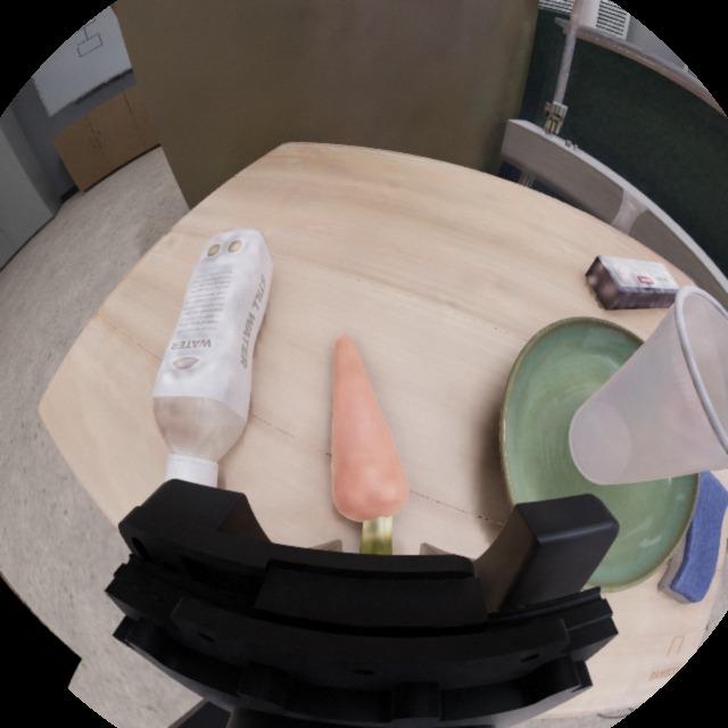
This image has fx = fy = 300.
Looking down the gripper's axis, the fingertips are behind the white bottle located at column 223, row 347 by 2 inches.
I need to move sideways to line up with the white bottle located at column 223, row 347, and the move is 4 inches left.
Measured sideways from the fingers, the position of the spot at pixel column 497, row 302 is 4 inches right.
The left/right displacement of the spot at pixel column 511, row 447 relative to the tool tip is 3 inches right.
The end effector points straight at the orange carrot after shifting 1 inch left and 2 inches up.
